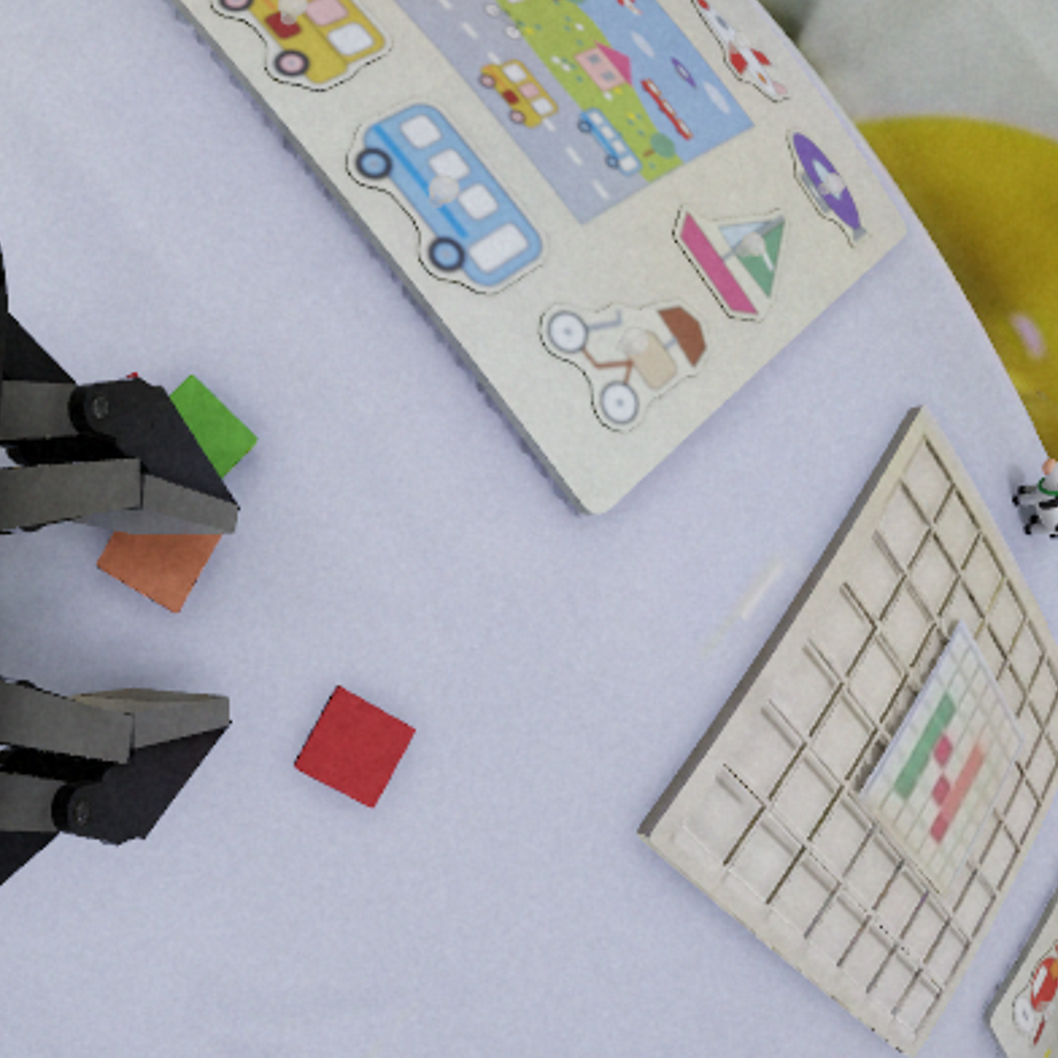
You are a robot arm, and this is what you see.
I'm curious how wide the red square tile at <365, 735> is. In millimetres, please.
25
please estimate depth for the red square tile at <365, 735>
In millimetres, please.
209
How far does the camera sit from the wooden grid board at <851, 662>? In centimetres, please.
28.7
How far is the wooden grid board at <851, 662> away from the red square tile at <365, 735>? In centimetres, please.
18.4
